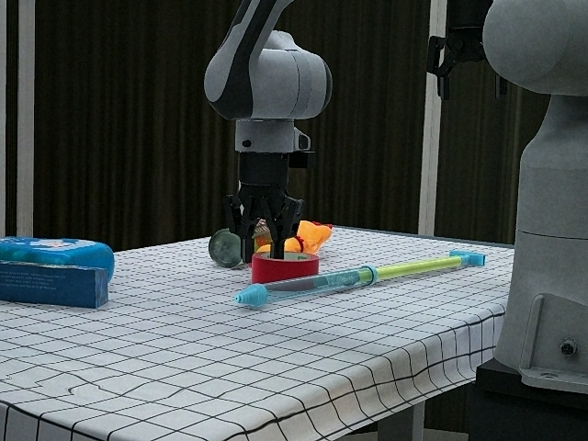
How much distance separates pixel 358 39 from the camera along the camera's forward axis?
7.652 feet

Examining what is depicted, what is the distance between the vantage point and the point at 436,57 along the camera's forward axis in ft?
5.242

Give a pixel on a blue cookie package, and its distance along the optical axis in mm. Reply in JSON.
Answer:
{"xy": [69, 294], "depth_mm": 1262}

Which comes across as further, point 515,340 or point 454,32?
point 454,32

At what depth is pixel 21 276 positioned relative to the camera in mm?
1272

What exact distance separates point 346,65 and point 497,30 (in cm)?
144.2

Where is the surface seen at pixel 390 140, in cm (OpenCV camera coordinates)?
(23.6, -19.8, 240.7)

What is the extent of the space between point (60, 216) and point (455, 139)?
0.977 m

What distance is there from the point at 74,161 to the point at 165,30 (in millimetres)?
361

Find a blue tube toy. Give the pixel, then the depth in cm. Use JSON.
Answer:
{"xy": [271, 294], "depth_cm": 131.5}

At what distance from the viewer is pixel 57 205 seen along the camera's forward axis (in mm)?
2237

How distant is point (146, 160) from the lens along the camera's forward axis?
7.324 feet

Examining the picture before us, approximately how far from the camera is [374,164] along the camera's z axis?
2394 millimetres

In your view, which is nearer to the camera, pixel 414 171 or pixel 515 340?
pixel 515 340

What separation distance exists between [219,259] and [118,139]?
71.0 centimetres

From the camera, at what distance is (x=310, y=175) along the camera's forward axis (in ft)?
7.604

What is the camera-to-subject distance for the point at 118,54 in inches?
86.69

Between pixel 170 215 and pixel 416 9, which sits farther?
pixel 416 9

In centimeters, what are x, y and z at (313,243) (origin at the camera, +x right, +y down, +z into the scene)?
(3.4, 4.1, 169.7)
